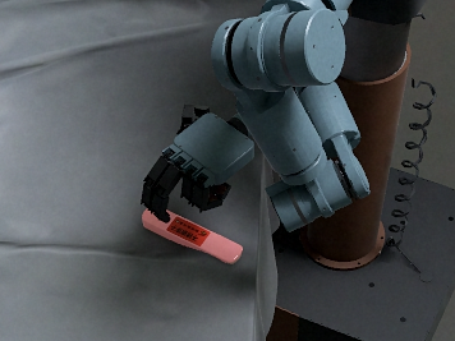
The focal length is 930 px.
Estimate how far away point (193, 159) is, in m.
1.484
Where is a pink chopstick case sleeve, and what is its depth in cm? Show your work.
Location: (220, 248)
Edge pixels: (143, 212), (237, 257)
Span in the image = √((237 − 143)² + (257 − 212)²) = 104 px
True span ≈ 19.3 cm
Depth = focal length × true span ÷ span in the image = 930 × 19.3 ÷ 104 = 172.6 cm
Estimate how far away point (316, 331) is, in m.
2.082
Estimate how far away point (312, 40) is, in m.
1.140
